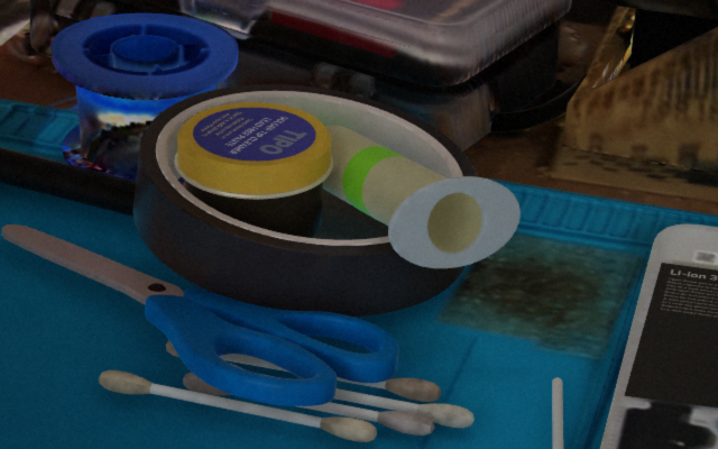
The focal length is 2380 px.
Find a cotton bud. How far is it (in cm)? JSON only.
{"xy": [336, 423], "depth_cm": 57.2}
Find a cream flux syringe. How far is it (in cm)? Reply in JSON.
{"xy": [479, 220], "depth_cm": 60.0}
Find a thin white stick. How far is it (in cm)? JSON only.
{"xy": [555, 382], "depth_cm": 59.5}
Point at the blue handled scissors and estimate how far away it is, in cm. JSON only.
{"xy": [236, 328], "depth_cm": 59.6}
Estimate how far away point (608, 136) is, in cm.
72.1
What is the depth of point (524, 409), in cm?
59.0
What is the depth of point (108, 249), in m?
0.655
